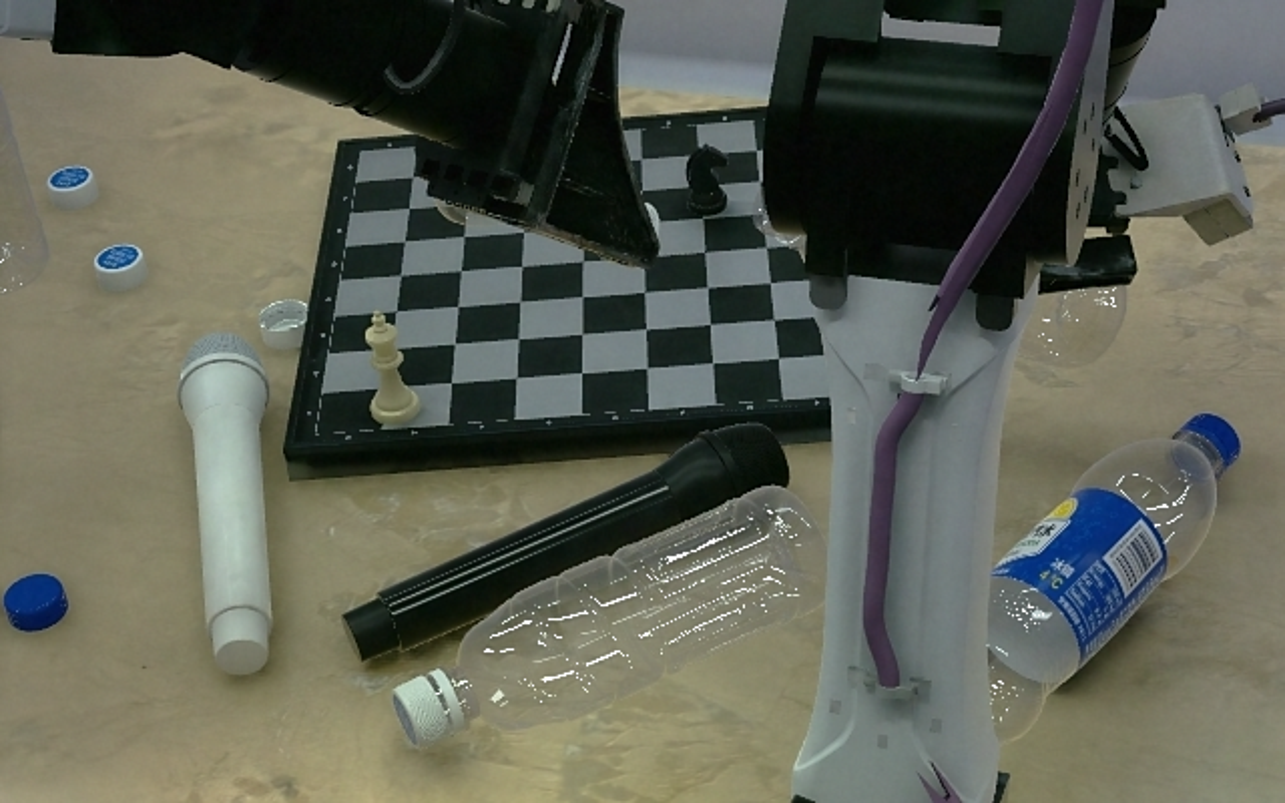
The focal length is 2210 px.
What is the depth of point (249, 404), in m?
1.175
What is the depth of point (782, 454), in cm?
109.9
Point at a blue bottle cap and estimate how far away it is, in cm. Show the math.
Location: (21, 605)
Edge pixels: (6, 612), (66, 592)
Size in pixels = sqrt((66 - 6)**2 + (612 - 592)**2) = 63 px
True size ~ 3.0 cm
Depth = focal length * true size / size in pixels = 2210 * 3.0 / 63 = 105.2 cm
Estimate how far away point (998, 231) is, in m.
0.629
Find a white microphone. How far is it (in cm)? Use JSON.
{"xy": [233, 480], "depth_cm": 112.1}
